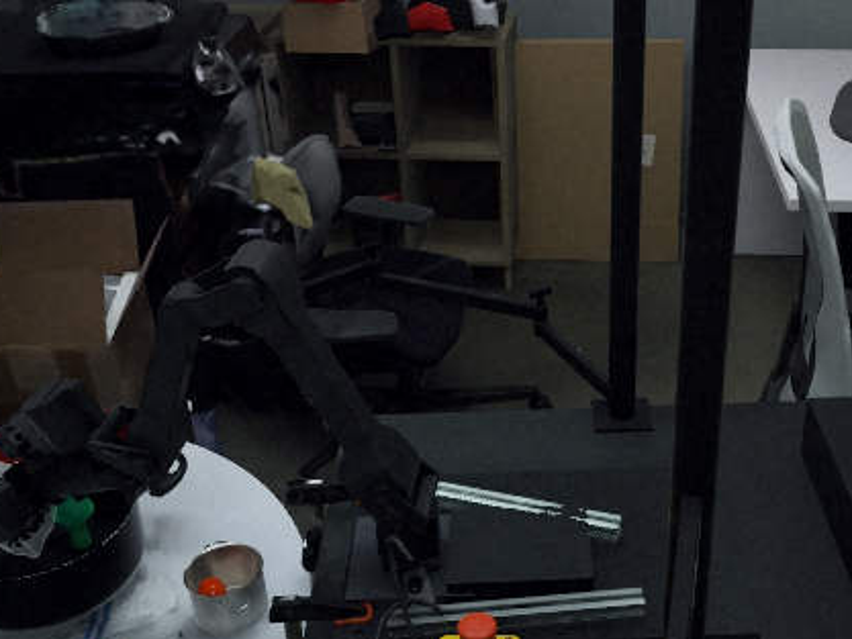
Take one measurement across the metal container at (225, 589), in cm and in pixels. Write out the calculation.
Actual span ≈ 11.8 cm
Opposite edges: (219, 541), (232, 634)
Span in pixels = √((232 - 219)² + (634 - 541)²) = 94 px
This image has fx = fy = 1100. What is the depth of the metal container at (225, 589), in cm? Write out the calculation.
Depth = focal length × actual span / span in pixels = 1100 × 11.8 / 94 = 138.1 cm
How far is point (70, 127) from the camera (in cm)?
249.1
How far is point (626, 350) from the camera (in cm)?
145.1
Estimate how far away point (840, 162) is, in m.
2.606
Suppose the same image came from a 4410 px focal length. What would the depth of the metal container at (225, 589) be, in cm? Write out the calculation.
Depth = focal length × actual span / span in pixels = 4410 × 11.8 / 94 = 553.6 cm
